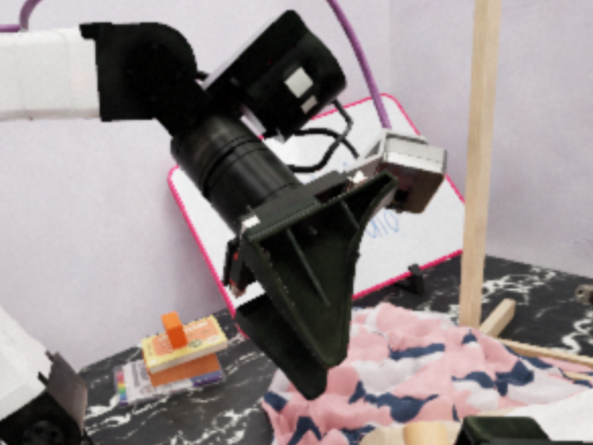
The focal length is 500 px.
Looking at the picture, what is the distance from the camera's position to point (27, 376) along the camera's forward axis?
13.86 inches

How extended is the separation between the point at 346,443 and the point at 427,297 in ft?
1.216

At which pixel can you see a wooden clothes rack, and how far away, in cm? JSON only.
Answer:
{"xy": [486, 76], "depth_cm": 54.2}

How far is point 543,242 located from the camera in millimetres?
905

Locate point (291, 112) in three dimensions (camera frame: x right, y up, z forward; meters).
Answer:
(-0.010, 0.071, 0.367)

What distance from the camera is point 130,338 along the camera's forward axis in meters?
0.787

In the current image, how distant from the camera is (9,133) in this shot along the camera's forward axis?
612mm

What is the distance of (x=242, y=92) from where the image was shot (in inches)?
14.73

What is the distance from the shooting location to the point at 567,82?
82.7cm

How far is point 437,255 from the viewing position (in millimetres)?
843

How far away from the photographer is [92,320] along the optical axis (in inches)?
29.00

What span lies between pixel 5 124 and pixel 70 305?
28.0 cm

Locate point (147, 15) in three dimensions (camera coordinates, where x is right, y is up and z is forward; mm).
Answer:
(-219, 287, 724)

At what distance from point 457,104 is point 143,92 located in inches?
28.25
